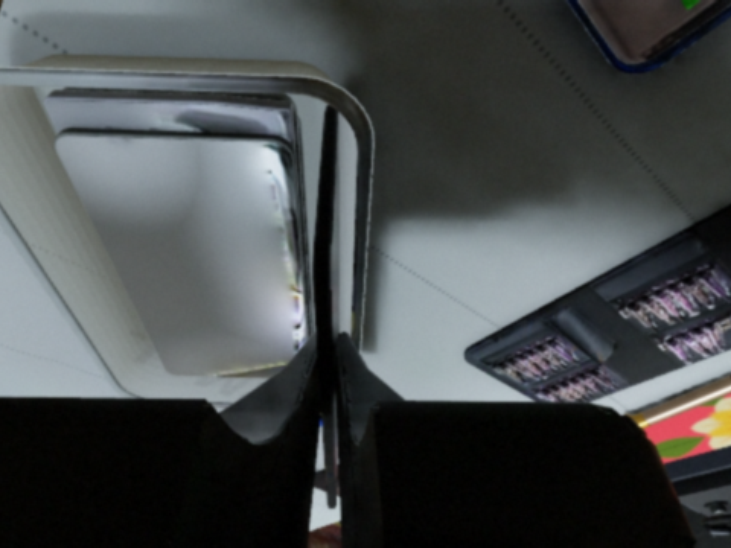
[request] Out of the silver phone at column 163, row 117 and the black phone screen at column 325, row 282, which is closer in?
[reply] The black phone screen.
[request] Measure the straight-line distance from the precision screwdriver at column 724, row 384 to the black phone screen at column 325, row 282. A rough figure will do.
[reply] Approx. 29 centimetres.
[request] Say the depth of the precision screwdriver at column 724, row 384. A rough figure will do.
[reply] Approx. 28 centimetres.
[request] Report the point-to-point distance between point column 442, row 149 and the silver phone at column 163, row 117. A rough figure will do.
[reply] Approx. 9 centimetres.
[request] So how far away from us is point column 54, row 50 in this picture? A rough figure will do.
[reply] Approx. 15 centimetres.
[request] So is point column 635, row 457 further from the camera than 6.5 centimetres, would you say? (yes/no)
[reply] No.
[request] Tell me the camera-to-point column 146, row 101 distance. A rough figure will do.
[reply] Approx. 14 centimetres.
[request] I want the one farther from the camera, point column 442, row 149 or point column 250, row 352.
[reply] Point column 250, row 352.
